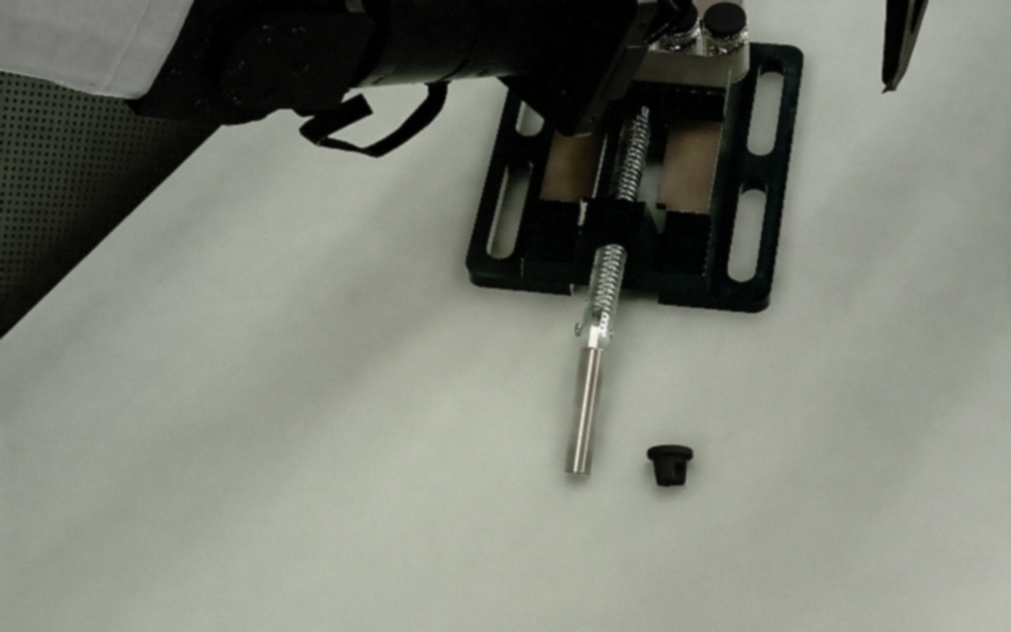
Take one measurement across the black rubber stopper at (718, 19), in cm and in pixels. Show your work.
True size: about 1.9 cm
Edges: (702, 19), (746, 19)
Size in pixels = 746 - 702 = 44 px
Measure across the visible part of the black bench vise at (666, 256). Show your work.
True size: about 13.6 cm
Edges: (472, 230), (775, 272)
Size in pixels = sqrt((775 - 472)^2 + (272 - 230)^2) = 306 px
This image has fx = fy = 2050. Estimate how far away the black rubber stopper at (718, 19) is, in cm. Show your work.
Depth = focal length * true size / size in pixels = 2050 * 1.9 / 44 = 88.5 cm
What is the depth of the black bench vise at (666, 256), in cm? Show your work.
Depth = focal length * true size / size in pixels = 2050 * 13.6 / 306 = 91.1 cm
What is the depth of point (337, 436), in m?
0.87
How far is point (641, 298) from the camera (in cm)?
90.1
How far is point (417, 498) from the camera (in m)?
0.85
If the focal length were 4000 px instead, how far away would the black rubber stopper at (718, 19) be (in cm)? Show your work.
Depth = focal length * true size / size in pixels = 4000 * 1.9 / 44 = 172.7 cm
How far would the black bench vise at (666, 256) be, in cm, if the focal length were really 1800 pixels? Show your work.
Depth = focal length * true size / size in pixels = 1800 * 13.6 / 306 = 80.0 cm
